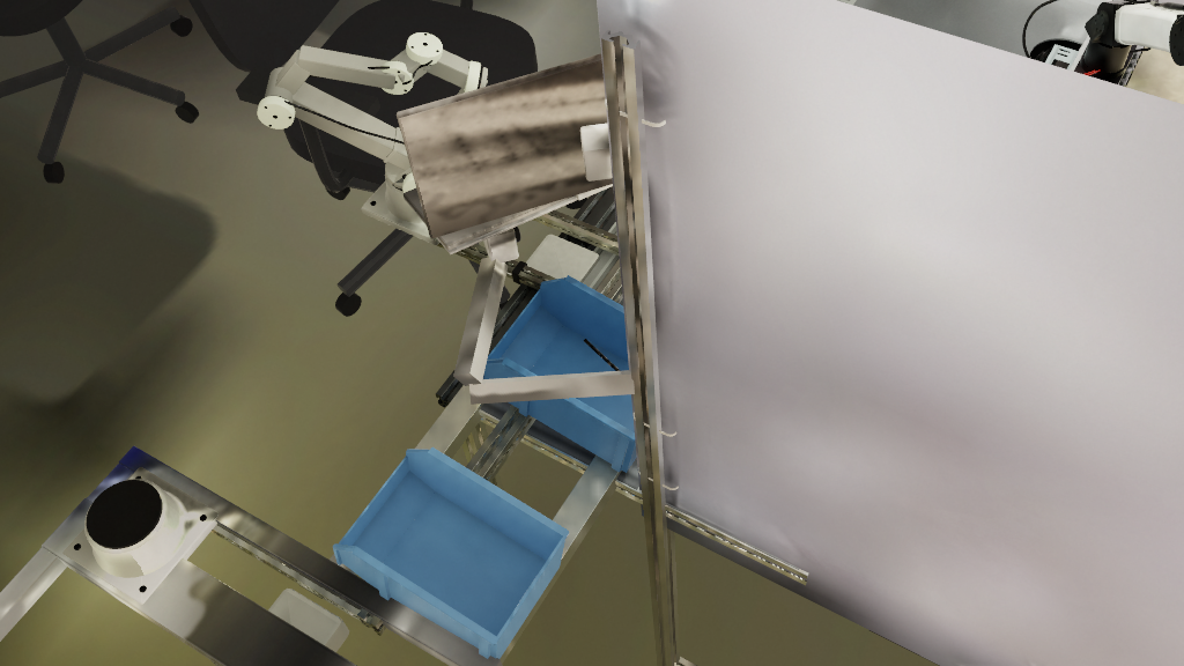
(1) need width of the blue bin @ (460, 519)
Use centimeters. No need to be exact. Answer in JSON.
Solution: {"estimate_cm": 24}
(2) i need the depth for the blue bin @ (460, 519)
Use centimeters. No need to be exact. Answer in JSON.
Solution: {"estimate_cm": 148}
